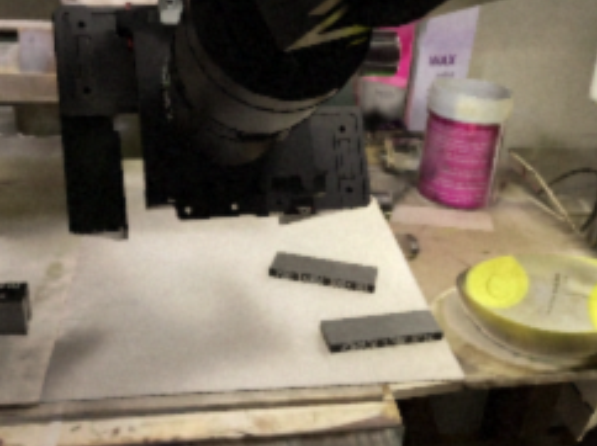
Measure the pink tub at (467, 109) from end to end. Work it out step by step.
True size ≈ 16.5 cm
Endpoints: (455, 209), (473, 79)
Size in the image = √((473 - 455)² + (209 - 79)²) = 131 px
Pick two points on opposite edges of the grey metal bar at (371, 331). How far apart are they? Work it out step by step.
True size ≈ 7.2 cm
Endpoints: (323, 337), (438, 323)
Size in the image = √((438 - 323)² + (337 - 323)²) = 116 px
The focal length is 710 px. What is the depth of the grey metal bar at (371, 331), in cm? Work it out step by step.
Depth = focal length × true size / size in the image = 710 × 7.2 / 116 = 44.1 cm
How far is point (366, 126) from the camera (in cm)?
104.6
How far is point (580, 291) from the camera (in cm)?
65.0
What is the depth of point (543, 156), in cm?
113.8
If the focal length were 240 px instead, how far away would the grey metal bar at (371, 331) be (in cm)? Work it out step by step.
Depth = focal length × true size / size in the image = 240 × 7.2 / 116 = 14.9 cm
